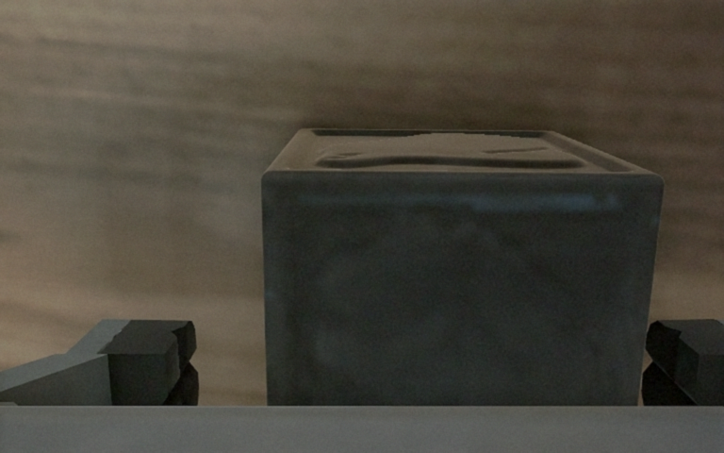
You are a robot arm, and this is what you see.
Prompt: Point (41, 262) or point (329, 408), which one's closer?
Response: point (329, 408)

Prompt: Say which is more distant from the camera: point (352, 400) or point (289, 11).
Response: point (289, 11)

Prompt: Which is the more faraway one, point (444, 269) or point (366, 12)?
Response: point (366, 12)

